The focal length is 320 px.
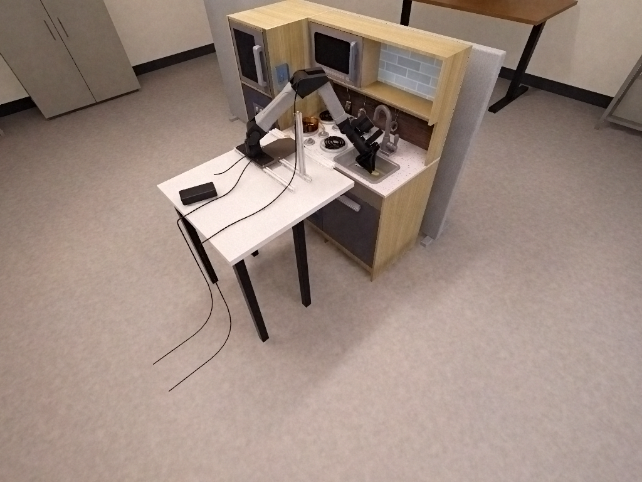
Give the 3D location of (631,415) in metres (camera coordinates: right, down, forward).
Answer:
(1.236, 0.694, 1.295)

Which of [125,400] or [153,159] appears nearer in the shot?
[125,400]

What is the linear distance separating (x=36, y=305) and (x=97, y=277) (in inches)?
11.80

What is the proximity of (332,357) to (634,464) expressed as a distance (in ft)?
3.828

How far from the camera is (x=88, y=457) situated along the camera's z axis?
1.247m

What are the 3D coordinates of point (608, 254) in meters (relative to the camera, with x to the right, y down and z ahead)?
(1.621, 0.076, 1.832)

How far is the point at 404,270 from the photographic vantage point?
5.882 ft

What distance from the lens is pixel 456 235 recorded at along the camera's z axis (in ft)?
6.417

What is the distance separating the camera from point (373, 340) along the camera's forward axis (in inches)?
60.23

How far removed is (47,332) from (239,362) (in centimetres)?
99.0

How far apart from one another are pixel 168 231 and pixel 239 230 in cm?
114.5

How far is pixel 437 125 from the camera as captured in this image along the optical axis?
127.5cm

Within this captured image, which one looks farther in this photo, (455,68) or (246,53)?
(246,53)

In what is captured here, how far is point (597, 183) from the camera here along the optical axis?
7.358 feet

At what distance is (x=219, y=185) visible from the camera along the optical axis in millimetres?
1287

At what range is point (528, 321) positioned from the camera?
1.573m

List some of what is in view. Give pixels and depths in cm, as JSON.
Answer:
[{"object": "microwave door", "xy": [343, 49], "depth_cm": 136.1}, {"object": "cabinet door", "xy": [347, 210], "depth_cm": 155.5}, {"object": "black rectangular box", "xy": [204, 190], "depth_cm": 121.5}, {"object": "freezer door", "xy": [242, 34], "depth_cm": 143.2}]

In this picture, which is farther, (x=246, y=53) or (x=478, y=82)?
(x=246, y=53)
